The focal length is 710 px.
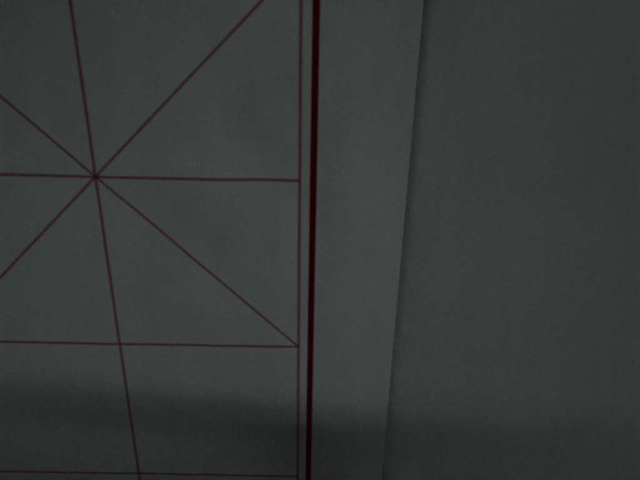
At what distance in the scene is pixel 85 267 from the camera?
4.38 inches

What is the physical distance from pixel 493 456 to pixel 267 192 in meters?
0.07

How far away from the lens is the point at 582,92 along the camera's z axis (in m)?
0.10

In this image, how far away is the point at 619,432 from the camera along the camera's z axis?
0.431 feet

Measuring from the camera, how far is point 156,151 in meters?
0.10

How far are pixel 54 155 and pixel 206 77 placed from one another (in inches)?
1.00

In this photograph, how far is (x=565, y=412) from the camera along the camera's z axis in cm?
12.9

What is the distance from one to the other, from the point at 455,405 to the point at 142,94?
76 millimetres

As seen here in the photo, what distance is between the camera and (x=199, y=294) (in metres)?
0.11

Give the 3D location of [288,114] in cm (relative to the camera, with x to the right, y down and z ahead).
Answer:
(-0.4, -1.8, 9.9)

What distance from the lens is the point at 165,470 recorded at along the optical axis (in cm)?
13.3

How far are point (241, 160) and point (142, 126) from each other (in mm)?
15

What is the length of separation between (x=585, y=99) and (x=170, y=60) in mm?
58

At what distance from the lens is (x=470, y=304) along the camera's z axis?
11.8cm

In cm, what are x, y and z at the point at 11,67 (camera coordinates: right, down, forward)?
(-4.2, -2.3, 9.6)

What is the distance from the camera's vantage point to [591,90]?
0.328ft

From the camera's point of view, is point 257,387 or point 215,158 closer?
point 215,158

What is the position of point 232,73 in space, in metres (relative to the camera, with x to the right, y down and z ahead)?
(-0.012, -0.023, 0.096)

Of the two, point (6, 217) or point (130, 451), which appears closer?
point (6, 217)

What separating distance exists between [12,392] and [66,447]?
1.5 cm

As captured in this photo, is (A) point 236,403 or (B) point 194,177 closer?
(B) point 194,177
